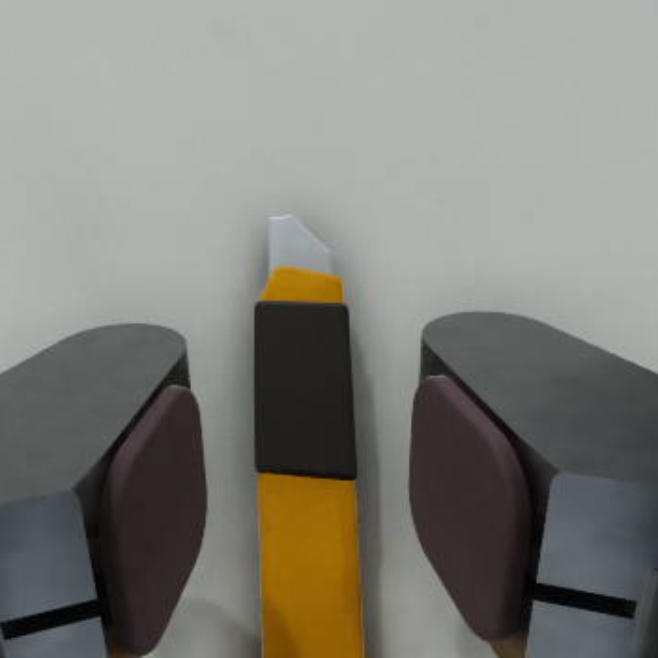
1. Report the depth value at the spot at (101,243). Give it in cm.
about 15.7 centimeters
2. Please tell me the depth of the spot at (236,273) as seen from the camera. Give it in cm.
about 15.6 centimeters
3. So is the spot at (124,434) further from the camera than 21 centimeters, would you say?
nope
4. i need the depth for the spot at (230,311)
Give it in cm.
about 15.3 centimeters
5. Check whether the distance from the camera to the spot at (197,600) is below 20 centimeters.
yep
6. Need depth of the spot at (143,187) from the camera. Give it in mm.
about 161 millimeters
